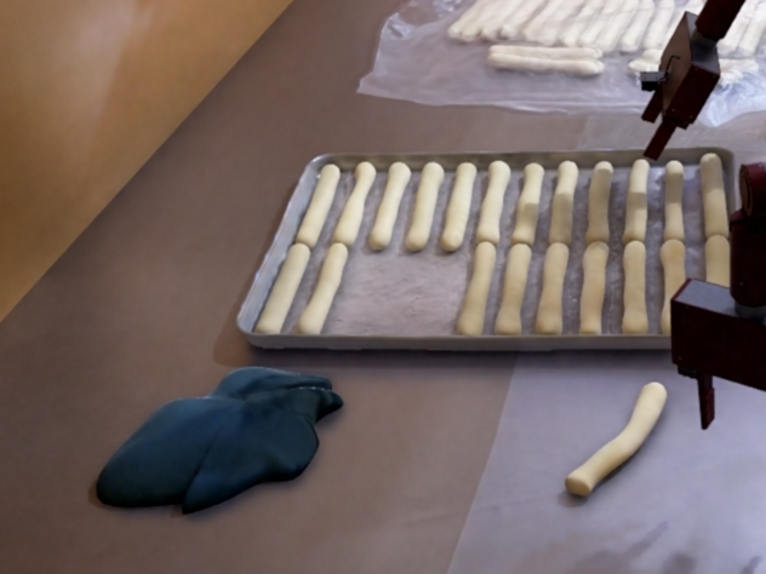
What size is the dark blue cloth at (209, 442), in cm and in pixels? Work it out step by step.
Real span ~ 30.1 cm
Edge pixels: (97, 480), (342, 398)
Span in the image = sqrt((342 - 97)**2 + (480 - 398)**2) = 258 px
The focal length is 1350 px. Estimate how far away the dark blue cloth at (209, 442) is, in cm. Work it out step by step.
Depth = focal length * real span / span in the image = 1350 * 30.1 / 258 = 157.5 cm
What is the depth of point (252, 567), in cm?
145.4
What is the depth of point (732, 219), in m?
1.27
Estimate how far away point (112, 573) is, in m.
1.47
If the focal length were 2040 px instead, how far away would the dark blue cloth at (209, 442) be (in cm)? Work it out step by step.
Depth = focal length * real span / span in the image = 2040 * 30.1 / 258 = 238.0 cm
